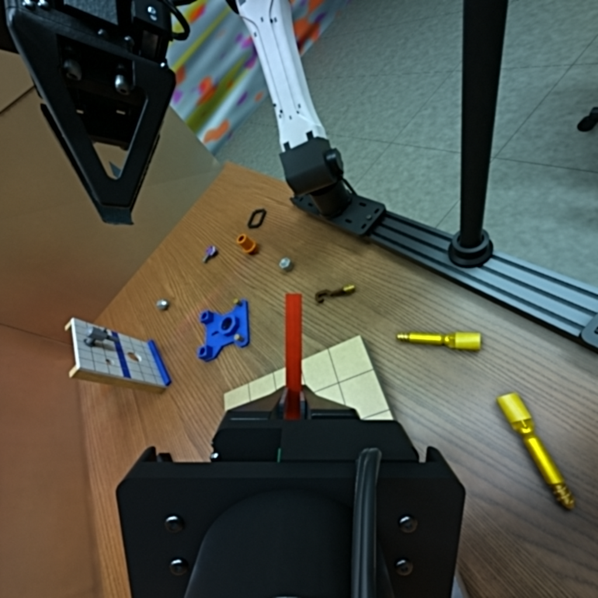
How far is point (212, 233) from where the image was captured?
783mm

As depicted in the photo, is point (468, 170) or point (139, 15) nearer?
point (139, 15)

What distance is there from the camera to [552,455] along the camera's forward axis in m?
0.28

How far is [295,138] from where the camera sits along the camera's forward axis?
1.321ft

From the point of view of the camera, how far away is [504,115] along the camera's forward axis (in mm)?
1360

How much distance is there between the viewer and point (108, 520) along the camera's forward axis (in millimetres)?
509

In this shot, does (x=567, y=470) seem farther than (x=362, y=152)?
No

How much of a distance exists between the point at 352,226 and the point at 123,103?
0.36 metres

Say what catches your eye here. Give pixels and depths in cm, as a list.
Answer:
- wall [98,342]: 54.5 cm
- faceplate [242,328]: 54.9 cm

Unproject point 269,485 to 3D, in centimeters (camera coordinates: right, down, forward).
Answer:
(-0.9, 5.4, 7.8)

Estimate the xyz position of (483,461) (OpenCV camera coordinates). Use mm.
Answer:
(203, 179, 298)

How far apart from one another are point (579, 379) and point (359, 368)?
0.764 ft

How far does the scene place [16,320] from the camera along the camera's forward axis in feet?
2.51

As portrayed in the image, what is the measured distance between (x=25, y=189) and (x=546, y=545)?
3.635 ft

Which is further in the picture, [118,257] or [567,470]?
[118,257]

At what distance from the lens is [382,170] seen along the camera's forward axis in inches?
62.95

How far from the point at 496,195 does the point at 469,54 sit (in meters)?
1.29

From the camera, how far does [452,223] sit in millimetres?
1240
